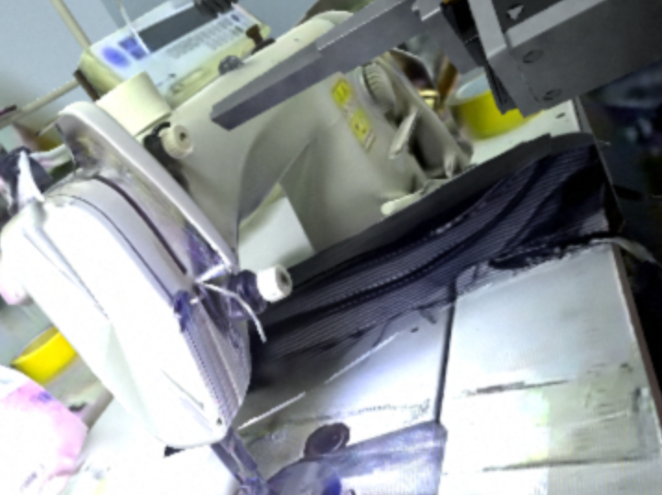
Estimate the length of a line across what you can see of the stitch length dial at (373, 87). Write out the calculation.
Real size ≈ 4.5 cm
Endpoints: (364, 68), (386, 112)
Size in the image = sqrt((386 - 364)^2 + (112 - 68)^2) = 49 px
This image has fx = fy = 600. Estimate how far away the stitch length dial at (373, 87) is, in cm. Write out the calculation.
Distance = focal length * real size / size in the image = 600 * 4.5 / 49 = 55.1 cm
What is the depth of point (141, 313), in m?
0.280
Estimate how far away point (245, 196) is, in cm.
37.3
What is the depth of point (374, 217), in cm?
53.1
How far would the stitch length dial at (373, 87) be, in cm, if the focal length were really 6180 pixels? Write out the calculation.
Distance = focal length * real size / size in the image = 6180 * 4.5 / 49 = 567.6 cm
